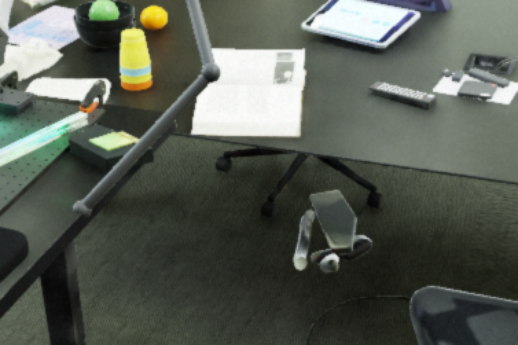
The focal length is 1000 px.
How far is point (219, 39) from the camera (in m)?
2.826
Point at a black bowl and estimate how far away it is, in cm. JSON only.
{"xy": [127, 19], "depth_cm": 272.9}
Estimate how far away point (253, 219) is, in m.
3.388
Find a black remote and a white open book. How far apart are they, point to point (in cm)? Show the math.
Black remote: pixel (390, 91), depth: about 245.7 cm
White open book: pixel (246, 80), depth: about 244.3 cm
Difference across the image: about 35.5 cm
Depth difference = 245.7 - 244.3 = 1.4 cm
Total distance = sqrt(difference across the image^2 + depth difference^2) = sqrt(35.5^2 + 1.4^2) = 35.5 cm
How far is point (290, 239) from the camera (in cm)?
327.4
